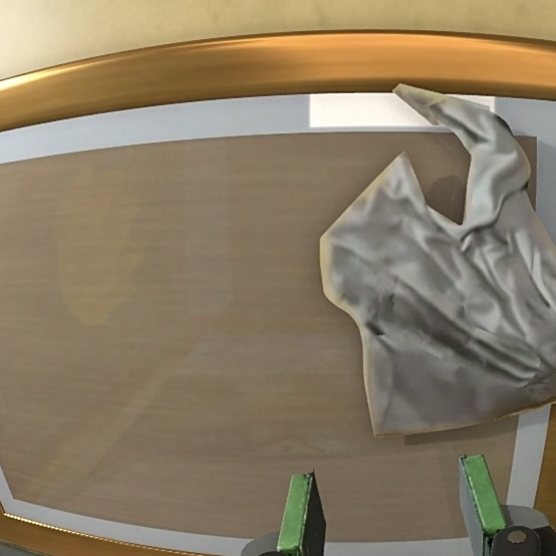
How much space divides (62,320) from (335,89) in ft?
0.67

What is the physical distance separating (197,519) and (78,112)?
0.26 metres

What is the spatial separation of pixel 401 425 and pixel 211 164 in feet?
0.55

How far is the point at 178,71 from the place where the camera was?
0.22m

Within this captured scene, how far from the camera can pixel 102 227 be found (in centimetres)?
25.5

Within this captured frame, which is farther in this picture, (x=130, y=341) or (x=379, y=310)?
(x=130, y=341)

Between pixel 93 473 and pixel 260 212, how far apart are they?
8.45 inches

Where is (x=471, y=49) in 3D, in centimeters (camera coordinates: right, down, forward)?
(8.7, -10.9, 19.3)

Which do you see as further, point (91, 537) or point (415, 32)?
point (91, 537)

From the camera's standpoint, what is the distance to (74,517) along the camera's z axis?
0.31m

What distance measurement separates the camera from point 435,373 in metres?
0.22

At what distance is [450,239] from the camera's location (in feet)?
0.67

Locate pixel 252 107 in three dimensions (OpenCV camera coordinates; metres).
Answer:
(-0.015, -0.083, 0.225)

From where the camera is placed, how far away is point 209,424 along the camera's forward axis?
26.9 centimetres

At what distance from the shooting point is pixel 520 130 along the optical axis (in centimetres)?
20.3

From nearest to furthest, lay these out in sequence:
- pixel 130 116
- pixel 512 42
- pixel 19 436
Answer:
1. pixel 512 42
2. pixel 130 116
3. pixel 19 436

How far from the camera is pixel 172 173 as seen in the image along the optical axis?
0.789 ft

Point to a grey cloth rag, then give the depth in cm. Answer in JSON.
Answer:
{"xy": [450, 339], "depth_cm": 21.4}
